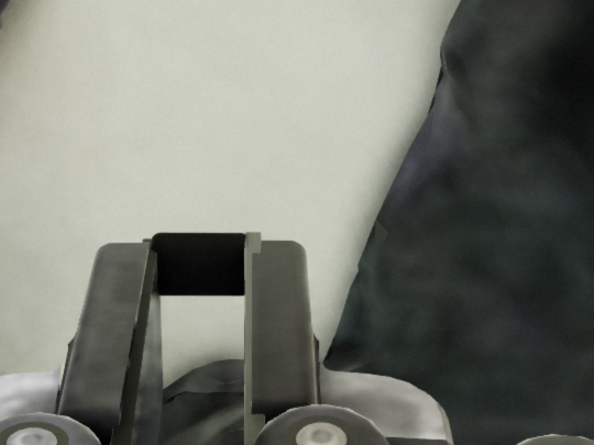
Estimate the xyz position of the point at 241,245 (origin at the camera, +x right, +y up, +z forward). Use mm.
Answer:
(-6, -3, 150)

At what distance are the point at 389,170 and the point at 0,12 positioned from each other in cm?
11.4

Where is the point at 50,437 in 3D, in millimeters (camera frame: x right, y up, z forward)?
(-21, -18, 110)

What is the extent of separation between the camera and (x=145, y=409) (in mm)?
134

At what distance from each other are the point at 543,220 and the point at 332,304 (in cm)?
8.6

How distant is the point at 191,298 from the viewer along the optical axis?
15.63 inches

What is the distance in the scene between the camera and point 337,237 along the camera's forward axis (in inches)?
14.86

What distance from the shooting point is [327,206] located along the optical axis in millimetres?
372

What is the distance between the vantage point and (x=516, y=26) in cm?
29.7

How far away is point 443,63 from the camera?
0.328 m

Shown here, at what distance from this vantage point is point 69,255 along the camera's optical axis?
39.6cm

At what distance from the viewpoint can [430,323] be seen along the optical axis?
35.8 centimetres

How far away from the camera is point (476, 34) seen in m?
0.302

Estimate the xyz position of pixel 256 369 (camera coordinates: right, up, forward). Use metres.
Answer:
(-0.004, -0.014, 0.126)
